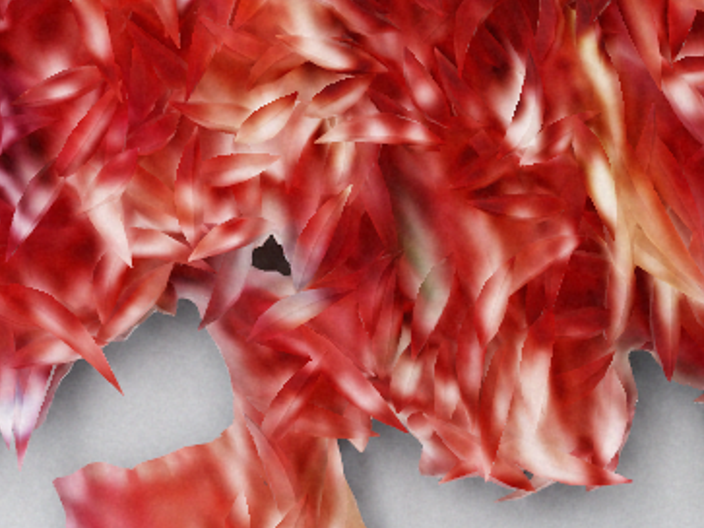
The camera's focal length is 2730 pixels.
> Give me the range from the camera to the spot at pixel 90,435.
40.4 cm
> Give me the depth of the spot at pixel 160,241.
39.6 cm
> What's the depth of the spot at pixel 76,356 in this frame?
39.3 cm
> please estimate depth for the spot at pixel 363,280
39.5 cm
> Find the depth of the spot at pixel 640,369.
41.0 cm
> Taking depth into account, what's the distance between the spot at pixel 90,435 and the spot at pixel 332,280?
4.3 cm
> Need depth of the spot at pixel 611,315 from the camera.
39.6 cm
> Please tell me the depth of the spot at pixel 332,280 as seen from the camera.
39.8 cm
